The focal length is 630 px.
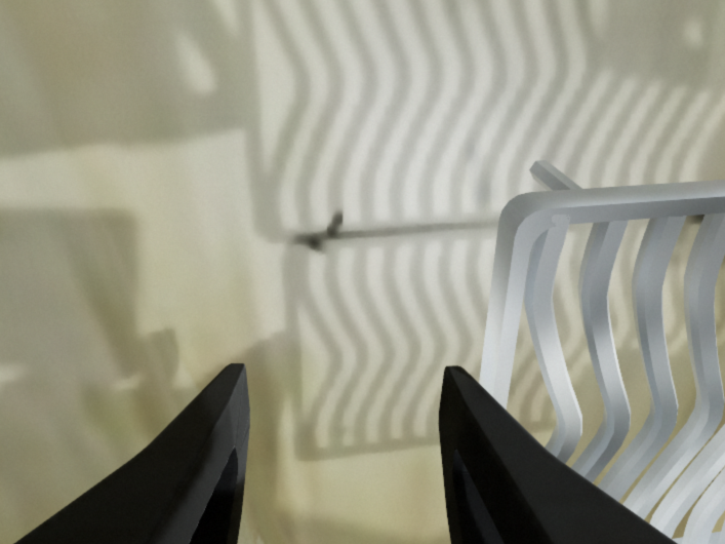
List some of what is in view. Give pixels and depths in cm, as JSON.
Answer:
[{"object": "slotted tray insert", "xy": [540, 219], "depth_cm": 8.6}]

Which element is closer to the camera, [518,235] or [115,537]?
[115,537]

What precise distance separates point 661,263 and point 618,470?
0.04 metres

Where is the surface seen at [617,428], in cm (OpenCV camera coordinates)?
(4.4, 2.7, 10.9)

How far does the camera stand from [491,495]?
0.08 meters

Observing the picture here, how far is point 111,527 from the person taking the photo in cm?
6.3

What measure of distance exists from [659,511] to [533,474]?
0.07 meters

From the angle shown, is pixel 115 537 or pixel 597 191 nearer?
pixel 115 537

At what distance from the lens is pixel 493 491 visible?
0.264 feet

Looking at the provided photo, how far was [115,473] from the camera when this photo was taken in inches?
2.87

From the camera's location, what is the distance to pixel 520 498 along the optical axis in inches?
2.77

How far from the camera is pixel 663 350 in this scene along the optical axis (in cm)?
10.2

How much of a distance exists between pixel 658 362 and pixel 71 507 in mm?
88

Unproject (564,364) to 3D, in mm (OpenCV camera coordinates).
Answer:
(32, 15, 100)

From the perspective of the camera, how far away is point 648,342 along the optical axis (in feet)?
0.33

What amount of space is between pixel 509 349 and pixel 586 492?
2.8 cm

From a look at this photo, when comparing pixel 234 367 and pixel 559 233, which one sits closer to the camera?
pixel 559 233

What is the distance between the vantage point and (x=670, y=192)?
0.09 meters
